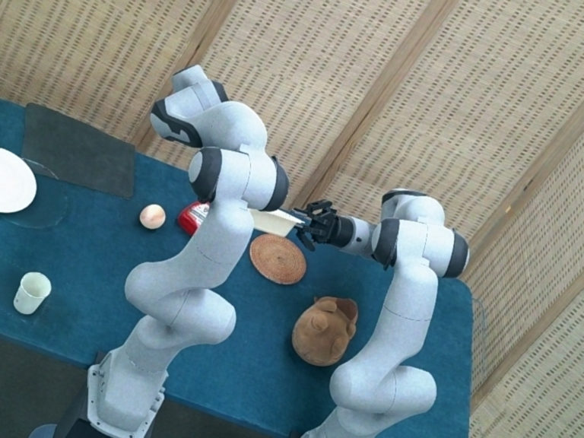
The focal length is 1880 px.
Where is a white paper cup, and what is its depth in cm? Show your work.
Location: (30, 289)
Edge pixels: (16, 308), (44, 275)
Span in the image = √((44 - 16)² + (308 - 275)²) = 43 px
Physical span ≈ 10.2 cm
Depth = focal length · physical span / span in the image = 1880 · 10.2 / 43 = 446.0 cm
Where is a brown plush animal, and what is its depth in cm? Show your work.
Location: (323, 338)
Edge pixels: (301, 314), (348, 341)
Span in the image = √((348 - 301)² + (341 - 314)²) = 54 px
Physical span ≈ 13.5 cm
Depth = focal length · physical span / span in the image = 1880 · 13.5 / 54 = 470.0 cm
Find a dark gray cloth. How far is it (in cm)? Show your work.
Location: (62, 138)
Edge pixels: (24, 135), (134, 165)
Span in the image = √((134 - 24)² + (165 - 135)²) = 114 px
Physical span ≈ 29.3 cm
Depth = focal length · physical span / span in the image = 1880 · 29.3 / 114 = 483.2 cm
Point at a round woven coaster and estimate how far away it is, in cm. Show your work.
Location: (271, 264)
Edge pixels: (252, 242), (303, 276)
Span in the image = √((303 - 252)² + (276 - 242)²) = 61 px
Physical span ≈ 15.6 cm
Depth = focal length · physical span / span in the image = 1880 · 15.6 / 61 = 480.8 cm
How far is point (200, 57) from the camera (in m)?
4.938
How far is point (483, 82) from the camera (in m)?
4.915
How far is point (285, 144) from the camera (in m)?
5.150
